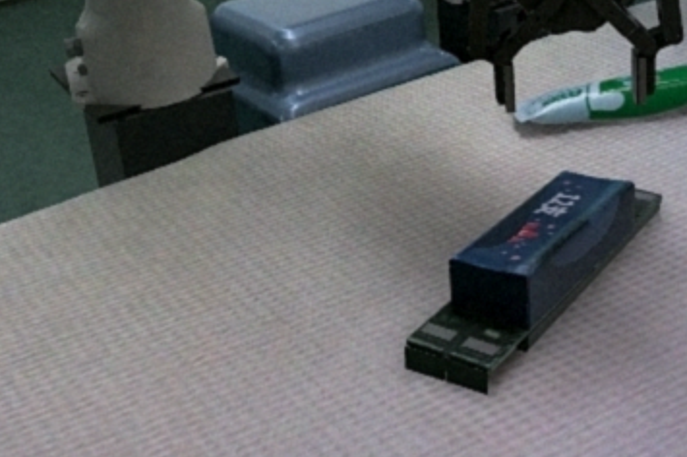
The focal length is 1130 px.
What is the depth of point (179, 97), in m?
1.248
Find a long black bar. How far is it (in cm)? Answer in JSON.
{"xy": [434, 337], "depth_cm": 74.5}
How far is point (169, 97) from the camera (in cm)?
124.4
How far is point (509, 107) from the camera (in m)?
0.830
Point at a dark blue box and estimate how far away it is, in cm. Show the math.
Location: (591, 217)
Edges: (511, 211), (578, 282)
Span in the image = sqrt((578 - 511)^2 + (282 - 211)^2) = 98 px
Physical span ≈ 6.8 cm
Distance from the camera = focal length * physical span / span in the image = 1130 * 6.8 / 98 = 78.4 cm
